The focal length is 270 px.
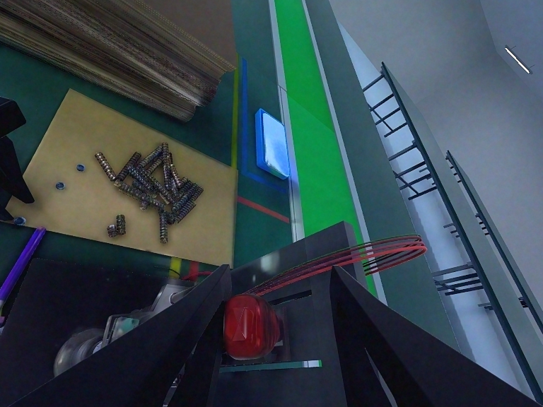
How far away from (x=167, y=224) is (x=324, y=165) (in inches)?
27.84

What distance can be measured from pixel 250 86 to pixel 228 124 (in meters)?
0.251

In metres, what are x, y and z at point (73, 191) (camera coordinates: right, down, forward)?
(-0.282, -0.017, 0.378)

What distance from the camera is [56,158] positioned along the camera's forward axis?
1.251 feet

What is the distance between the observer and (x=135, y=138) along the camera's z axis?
0.485 meters

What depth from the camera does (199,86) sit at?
19.08 inches

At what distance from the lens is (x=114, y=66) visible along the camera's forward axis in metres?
0.449

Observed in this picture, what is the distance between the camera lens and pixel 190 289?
0.255 metres

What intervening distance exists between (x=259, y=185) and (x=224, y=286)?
23.31 inches

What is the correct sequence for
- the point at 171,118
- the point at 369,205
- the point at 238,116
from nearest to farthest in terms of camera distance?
1. the point at 171,118
2. the point at 238,116
3. the point at 369,205

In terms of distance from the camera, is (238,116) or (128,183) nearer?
(128,183)

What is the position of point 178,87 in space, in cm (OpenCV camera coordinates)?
(-16.5, -20.7, 47.2)

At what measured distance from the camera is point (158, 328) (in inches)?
2.47

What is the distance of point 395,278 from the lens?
1035 mm

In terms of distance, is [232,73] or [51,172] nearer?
[51,172]

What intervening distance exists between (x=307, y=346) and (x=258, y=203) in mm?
496

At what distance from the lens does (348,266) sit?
166 mm

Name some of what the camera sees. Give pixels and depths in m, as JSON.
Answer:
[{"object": "blue bin", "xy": [270, 131], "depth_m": 0.776}, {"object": "purple pen", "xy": [32, 246], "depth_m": 0.315}]
